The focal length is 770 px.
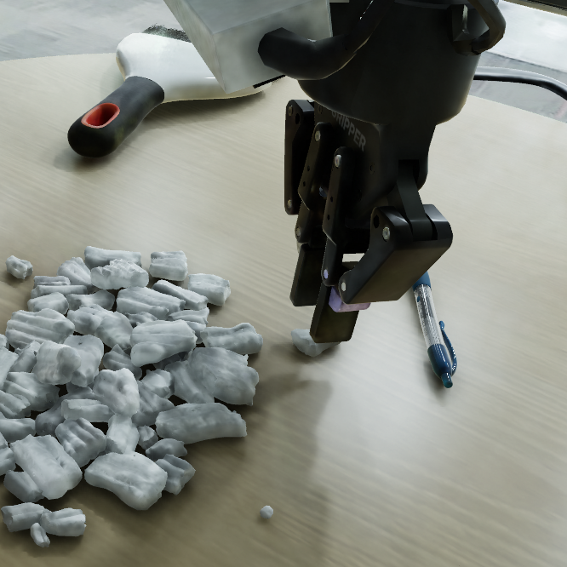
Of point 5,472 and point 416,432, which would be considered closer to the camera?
point 5,472

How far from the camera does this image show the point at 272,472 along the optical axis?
34.6 cm

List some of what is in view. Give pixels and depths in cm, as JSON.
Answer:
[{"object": "pen", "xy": [441, 360], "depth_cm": 41.8}]

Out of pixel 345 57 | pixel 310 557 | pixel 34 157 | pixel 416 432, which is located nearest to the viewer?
pixel 345 57

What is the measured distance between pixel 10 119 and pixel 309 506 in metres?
0.41

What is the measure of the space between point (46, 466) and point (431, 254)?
0.599 feet

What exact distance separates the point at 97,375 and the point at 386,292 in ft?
0.46

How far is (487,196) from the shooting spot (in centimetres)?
62.2

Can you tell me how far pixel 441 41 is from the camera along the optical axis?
0.982 ft

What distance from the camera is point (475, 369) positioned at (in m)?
0.43

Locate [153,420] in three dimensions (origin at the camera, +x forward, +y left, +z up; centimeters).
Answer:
(35.2, 6.0, -6.3)

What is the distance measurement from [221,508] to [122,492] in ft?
0.14

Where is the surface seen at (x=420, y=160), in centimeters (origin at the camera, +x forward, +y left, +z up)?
(32.8, -5.6, 5.1)

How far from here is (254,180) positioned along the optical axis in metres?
0.58

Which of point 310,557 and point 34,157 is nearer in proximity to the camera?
point 310,557

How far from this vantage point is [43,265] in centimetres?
44.7

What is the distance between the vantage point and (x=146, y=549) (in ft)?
0.99

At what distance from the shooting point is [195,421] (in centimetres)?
35.2
